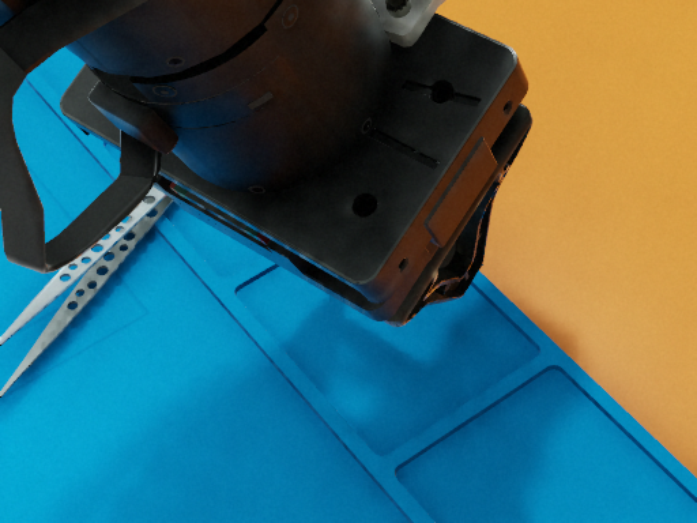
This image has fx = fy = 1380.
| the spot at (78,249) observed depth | 27.7 cm. |
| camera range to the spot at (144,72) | 26.3 cm. |
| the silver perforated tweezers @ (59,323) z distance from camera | 43.7 cm. |
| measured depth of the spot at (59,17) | 22.2 cm. |
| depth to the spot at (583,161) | 47.3 cm. |
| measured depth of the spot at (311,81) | 28.3 cm. |
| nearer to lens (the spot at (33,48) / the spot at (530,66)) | The spot at (33,48). |
